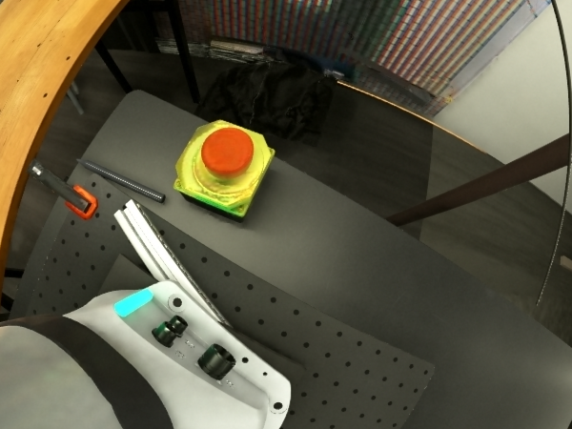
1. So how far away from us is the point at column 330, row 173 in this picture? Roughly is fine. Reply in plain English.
Approximately 129 cm.
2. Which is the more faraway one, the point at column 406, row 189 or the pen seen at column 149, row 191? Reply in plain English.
The point at column 406, row 189 is more distant.
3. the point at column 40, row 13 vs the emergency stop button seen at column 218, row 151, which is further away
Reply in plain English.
Farther: the point at column 40, row 13
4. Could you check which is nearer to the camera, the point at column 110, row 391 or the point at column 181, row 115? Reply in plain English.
That would be the point at column 110, row 391.
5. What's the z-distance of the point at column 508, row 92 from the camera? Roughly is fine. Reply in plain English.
Approximately 96 cm.
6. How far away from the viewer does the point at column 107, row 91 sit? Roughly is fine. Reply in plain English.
124 cm.
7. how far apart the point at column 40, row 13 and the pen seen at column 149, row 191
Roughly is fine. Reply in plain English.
About 61 cm.
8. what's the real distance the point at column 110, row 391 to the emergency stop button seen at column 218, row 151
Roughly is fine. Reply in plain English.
I get 17 cm.
